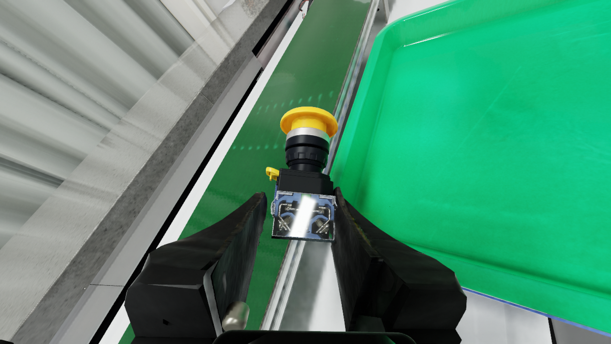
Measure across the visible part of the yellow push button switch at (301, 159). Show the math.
Actual size ≈ 7.2 cm
Opposite edges: (301, 240), (302, 106)
Apparent size = √((302 - 301)² + (240 - 106)²) = 134 px
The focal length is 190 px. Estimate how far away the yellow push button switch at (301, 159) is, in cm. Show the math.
Distance from the camera = focal length · actual size / apparent size = 190 · 7.2 / 134 = 10.2 cm
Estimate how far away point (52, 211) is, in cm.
46.9
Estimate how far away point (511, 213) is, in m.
0.13
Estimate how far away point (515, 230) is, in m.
0.12
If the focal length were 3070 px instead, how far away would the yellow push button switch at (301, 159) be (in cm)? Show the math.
Distance from the camera = focal length · actual size / apparent size = 3070 · 7.2 / 134 = 165.0 cm
